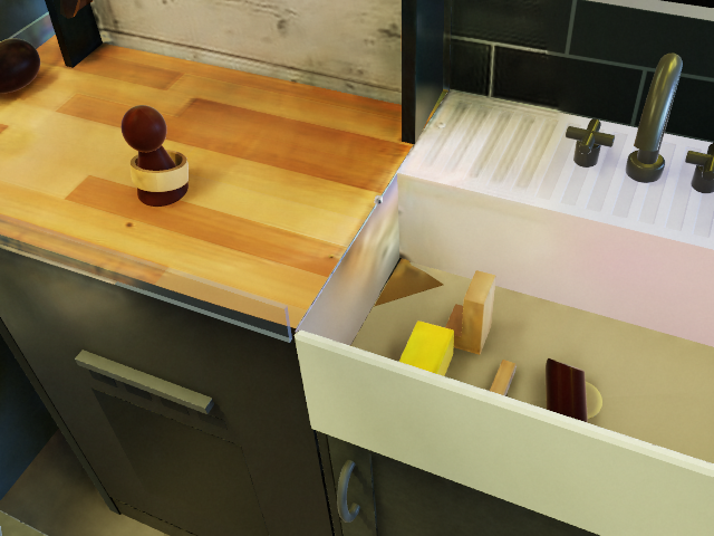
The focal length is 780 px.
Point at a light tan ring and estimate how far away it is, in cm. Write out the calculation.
Position in the image: (179, 172)
Endpoints: (130, 176), (188, 167)
Span in the image = √((188 − 130)² + (176 − 167)²) = 59 px
Real span ≈ 4.2 cm
Depth = focal length × real span / span in the image = 780 × 4.2 / 59 = 55.5 cm
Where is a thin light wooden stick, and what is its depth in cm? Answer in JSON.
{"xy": [503, 381], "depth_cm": 55.0}
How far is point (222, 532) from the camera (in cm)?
86.8
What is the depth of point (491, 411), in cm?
45.0
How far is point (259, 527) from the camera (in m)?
0.807
